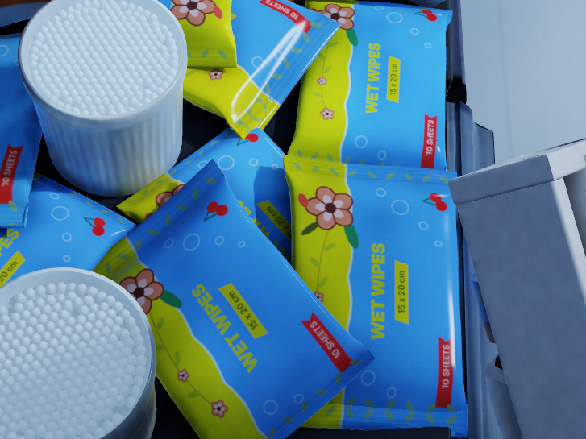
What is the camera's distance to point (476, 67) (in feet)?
5.887

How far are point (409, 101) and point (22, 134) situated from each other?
0.208 metres

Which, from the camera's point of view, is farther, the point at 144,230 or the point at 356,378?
the point at 144,230

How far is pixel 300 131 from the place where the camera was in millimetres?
490

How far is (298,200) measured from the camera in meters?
0.450

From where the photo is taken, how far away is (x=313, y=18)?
51.3 cm

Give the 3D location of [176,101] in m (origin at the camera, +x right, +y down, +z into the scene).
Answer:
(-0.056, -0.057, 0.438)

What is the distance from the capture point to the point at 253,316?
417 millimetres

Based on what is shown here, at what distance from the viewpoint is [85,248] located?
0.446 metres

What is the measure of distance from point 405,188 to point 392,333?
0.077 m

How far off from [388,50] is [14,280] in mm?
258

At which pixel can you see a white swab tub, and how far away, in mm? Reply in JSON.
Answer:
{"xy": [100, 65], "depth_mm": 417}

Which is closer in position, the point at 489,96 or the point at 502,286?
the point at 502,286

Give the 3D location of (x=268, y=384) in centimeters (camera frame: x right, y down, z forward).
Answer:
(-1.1, 7.4, 40.6)

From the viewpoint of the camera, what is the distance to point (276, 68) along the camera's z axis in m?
0.500

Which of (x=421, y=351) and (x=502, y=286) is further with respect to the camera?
(x=421, y=351)

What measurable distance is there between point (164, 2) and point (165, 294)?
0.527 ft

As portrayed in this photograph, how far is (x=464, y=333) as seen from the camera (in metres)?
0.465
